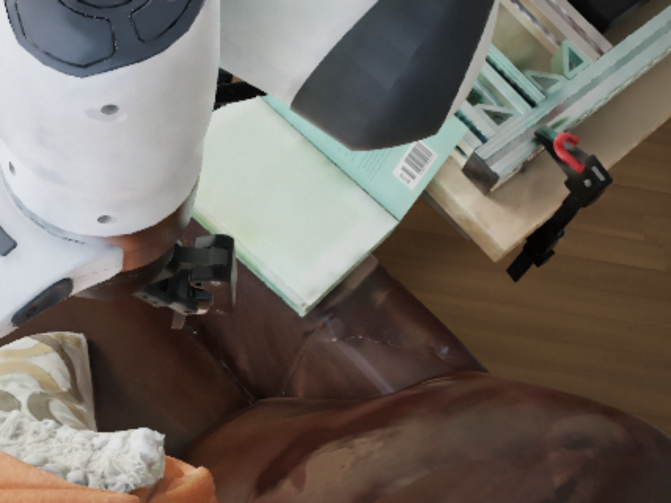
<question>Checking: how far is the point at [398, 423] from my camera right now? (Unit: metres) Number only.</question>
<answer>1.002</answer>
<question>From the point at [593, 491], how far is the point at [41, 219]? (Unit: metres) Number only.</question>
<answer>0.585</answer>
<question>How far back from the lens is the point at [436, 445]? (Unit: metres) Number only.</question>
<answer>0.940</answer>
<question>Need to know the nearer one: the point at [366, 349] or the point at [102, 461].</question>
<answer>point at [102, 461]</answer>
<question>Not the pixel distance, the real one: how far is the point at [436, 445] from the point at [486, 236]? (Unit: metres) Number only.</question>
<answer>0.252</answer>
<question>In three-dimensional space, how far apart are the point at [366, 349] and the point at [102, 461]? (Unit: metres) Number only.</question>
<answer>0.401</answer>
